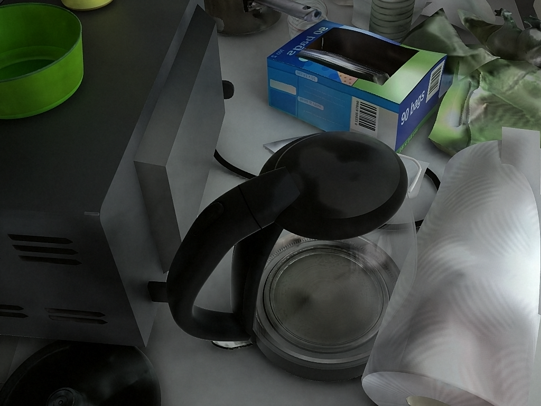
Question: Estimate depth: the bag box near 342,75. Round it.
Answer: The camera is 0.70 meters from the bag box near 342,75.

Question: Camera-to-spot at pixel 337,393 range? Round it.
Answer: The spot at pixel 337,393 sits about 0.52 meters away.

Question: Tell me the distance from the viewpoint to the kettle near 288,300. Round it.
Answer: Estimated at 0.45 meters.

Question: Determine whether the spot at pixel 451,332 is positioned farther from the camera than the spot at pixel 238,6. (yes/no)
Answer: No

Question: i need the depth for the spot at pixel 73,342
Round it.
Answer: It's roughly 0.54 meters from the lens.

